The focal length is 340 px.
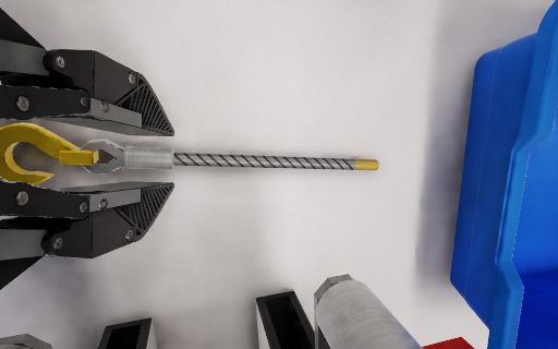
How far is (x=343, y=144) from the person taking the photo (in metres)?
0.238

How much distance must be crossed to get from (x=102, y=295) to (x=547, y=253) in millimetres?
373

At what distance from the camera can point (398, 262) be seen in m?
0.273

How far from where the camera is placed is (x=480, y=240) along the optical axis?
0.241 metres

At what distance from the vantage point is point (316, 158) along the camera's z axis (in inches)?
8.96

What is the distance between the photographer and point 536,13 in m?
0.250

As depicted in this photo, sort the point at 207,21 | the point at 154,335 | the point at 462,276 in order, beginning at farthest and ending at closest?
1. the point at 462,276
2. the point at 154,335
3. the point at 207,21

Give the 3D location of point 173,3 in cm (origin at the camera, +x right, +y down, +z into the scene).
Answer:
(-6.0, -9.8, 19.2)

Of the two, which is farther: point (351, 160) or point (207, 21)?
point (351, 160)

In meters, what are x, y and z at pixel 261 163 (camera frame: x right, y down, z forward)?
(-0.012, -0.007, 0.216)

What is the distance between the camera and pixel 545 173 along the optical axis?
28.5 centimetres

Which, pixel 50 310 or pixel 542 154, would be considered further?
pixel 542 154

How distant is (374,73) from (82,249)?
20.0 centimetres

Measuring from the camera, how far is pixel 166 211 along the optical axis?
219mm

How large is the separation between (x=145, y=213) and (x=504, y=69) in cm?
23.0

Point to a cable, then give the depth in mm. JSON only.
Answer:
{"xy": [82, 155], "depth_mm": 186}

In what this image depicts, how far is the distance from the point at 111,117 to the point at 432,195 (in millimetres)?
233

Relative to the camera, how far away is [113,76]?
0.434 ft
